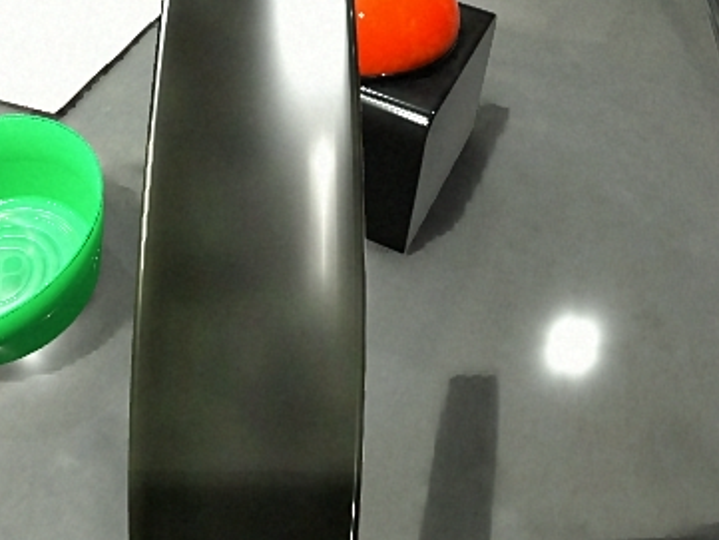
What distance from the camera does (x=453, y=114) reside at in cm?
27.5

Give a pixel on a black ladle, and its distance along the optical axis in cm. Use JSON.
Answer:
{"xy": [255, 479], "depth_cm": 5.8}

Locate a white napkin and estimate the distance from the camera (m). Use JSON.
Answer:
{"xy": [108, 4], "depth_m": 0.407}

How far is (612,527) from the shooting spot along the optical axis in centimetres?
23.0

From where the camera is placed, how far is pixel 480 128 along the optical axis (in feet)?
1.157

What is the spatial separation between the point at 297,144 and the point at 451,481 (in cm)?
20.2

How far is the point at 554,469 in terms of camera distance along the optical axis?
0.797 feet

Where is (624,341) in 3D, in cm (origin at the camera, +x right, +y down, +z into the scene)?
(11.6, 3.1, 27.8)

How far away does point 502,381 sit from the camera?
0.264m

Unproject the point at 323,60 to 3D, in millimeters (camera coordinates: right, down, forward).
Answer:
(-3, -20, 62)

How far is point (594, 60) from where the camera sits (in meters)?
0.401

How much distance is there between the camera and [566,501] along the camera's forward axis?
235mm

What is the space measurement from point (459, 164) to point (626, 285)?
10.3cm

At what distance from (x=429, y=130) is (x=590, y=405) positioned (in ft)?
0.417

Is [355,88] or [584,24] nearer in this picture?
[355,88]

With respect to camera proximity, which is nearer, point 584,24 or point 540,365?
point 540,365

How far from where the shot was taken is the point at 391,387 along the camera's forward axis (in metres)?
0.260
